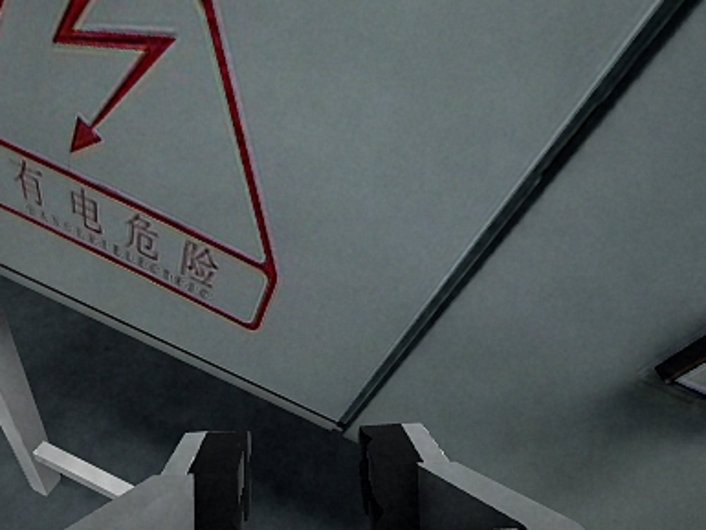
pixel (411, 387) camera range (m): 0.183
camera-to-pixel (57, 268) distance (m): 0.182
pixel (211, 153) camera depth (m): 0.124
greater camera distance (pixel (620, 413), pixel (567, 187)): pixel (620, 413)
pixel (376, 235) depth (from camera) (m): 0.134
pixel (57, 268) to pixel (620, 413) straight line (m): 0.297
